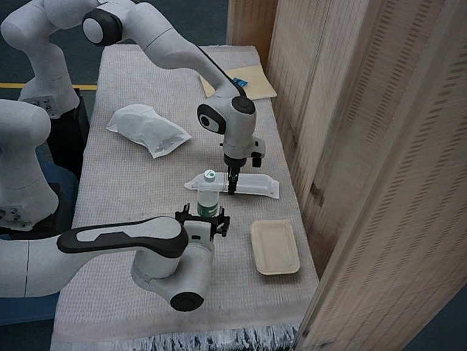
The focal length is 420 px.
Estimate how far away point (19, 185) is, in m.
1.137
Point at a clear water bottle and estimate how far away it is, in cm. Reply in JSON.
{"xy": [204, 195], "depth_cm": 117.6}
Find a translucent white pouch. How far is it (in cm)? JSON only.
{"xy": [134, 126], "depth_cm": 147.1}
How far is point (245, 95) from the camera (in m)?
1.283
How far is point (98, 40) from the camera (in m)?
1.169
